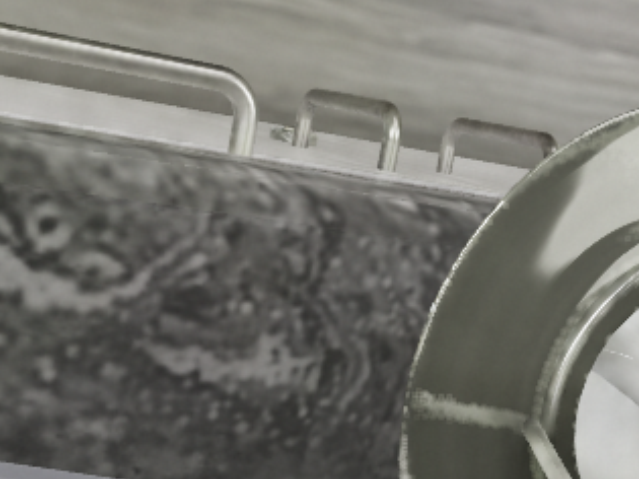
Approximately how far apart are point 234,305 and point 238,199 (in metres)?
0.023

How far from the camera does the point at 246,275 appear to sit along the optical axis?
314 millimetres

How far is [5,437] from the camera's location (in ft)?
0.981

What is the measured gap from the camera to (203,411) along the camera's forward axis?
31.5 centimetres

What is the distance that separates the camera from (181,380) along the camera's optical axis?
12.27 inches

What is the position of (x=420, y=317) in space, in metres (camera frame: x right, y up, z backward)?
(0.024, -0.018, -0.332)

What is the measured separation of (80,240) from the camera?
29.9 centimetres

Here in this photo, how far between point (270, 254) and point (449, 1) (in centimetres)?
100.7

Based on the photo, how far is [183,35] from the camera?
1.201m

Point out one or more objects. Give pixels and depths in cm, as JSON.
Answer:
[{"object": "coffee dripper stand", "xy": [508, 417], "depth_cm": 20.7}]

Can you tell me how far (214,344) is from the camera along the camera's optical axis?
0.313 meters

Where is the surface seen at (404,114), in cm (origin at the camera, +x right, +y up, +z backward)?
(7.8, 11.3, -129.0)

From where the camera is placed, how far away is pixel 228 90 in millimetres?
441
